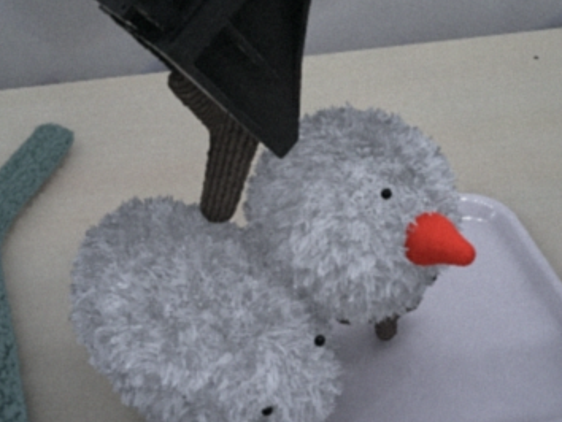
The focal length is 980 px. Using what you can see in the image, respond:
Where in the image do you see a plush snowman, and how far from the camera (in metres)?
[327,208], 0.438 metres

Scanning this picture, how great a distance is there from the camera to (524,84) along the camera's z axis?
79.3cm

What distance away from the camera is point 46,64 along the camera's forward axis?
2.651 ft

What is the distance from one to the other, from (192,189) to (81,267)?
246 millimetres

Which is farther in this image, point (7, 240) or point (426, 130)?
point (426, 130)

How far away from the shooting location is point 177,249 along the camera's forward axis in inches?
16.83

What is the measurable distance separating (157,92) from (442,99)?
0.226 metres

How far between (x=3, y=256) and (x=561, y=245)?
1.195 feet

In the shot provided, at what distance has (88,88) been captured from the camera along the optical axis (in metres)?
0.778

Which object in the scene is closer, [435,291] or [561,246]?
[435,291]

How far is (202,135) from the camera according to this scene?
0.732 m

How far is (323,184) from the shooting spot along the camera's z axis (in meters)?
0.439

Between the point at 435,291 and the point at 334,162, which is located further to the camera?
the point at 435,291

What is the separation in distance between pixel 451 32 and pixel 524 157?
20.7cm

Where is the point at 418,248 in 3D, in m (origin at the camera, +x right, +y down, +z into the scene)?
(0.061, 0.017, 0.438)

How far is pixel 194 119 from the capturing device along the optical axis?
747 millimetres

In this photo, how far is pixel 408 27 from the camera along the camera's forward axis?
87.2 centimetres

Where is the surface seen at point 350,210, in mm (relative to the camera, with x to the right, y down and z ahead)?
(31, 0, 434)
